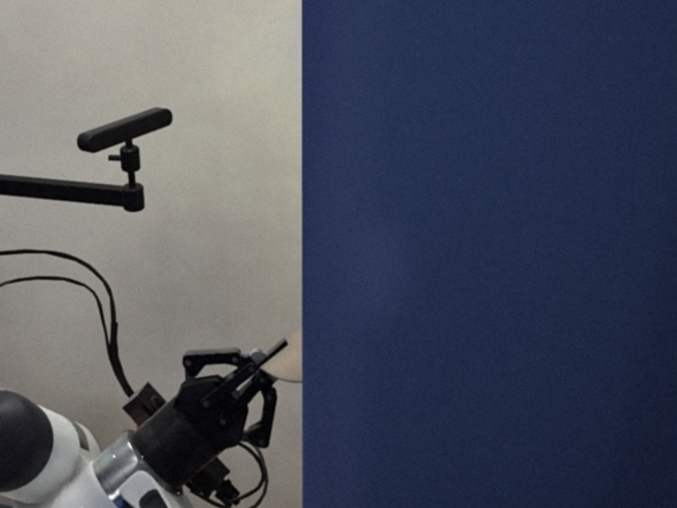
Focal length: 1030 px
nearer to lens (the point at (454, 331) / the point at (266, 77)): the point at (454, 331)
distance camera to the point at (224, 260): 2.42 m
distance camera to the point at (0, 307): 2.48 m
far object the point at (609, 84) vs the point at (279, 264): the point at (279, 264)
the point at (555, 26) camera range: 0.55 m
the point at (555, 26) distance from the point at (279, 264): 1.89 m
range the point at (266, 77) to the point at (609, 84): 1.68 m
